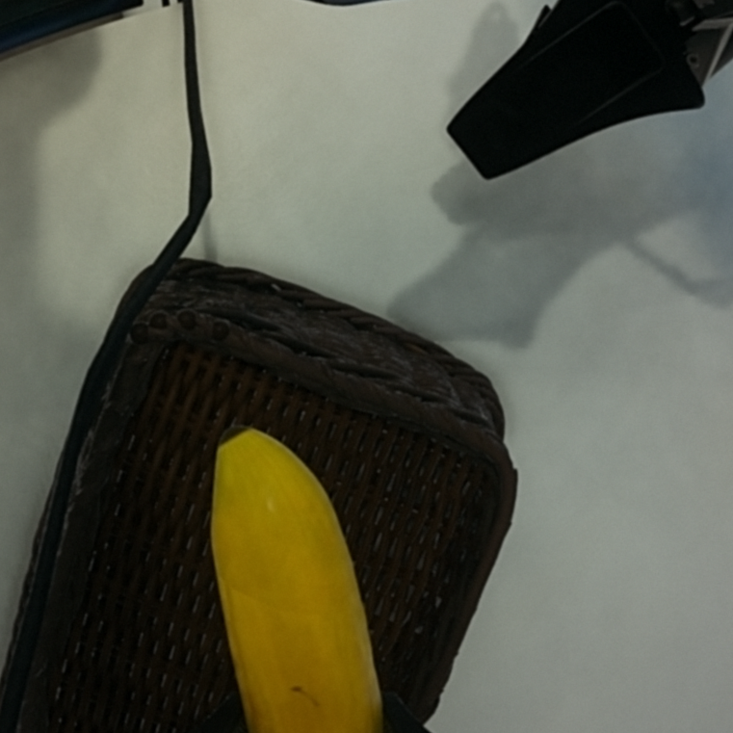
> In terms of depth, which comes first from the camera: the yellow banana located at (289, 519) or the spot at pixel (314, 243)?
yellow banana located at (289, 519)
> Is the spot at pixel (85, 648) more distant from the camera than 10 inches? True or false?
False.
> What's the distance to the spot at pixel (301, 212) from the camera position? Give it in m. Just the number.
0.291
